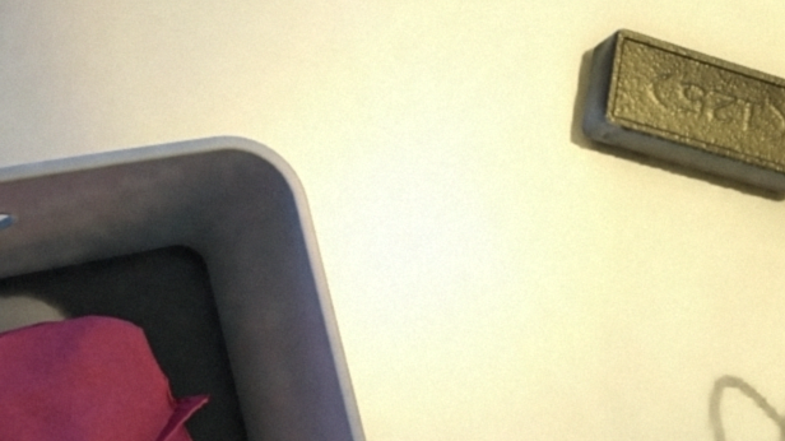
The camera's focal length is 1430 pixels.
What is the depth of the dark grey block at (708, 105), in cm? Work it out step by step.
Real size ≈ 5.6 cm
Edges: (691, 166), (722, 59)
Size in the image = √((722 - 691)² + (166 - 59)²) = 111 px
Depth = focal length × real size / size in the image = 1430 × 5.6 / 111 = 72.1 cm
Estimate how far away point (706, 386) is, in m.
0.727
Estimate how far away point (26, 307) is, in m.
0.612
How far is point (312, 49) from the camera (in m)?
0.678
